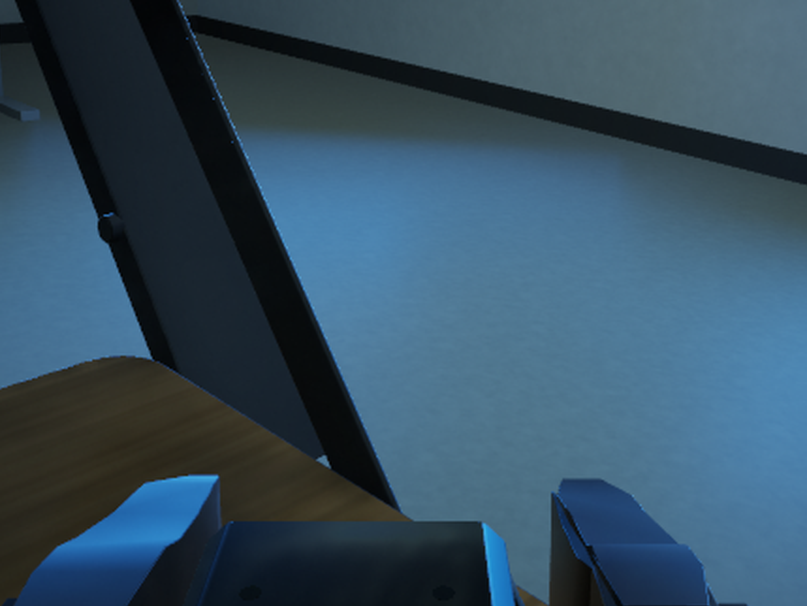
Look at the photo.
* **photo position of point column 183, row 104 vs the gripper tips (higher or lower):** higher
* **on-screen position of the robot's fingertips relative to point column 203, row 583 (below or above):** above
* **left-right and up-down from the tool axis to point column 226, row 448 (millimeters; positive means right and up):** (-37, -14)
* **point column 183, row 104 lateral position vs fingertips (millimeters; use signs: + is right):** -48
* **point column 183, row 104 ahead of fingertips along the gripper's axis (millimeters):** 80
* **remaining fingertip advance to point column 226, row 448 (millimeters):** 53
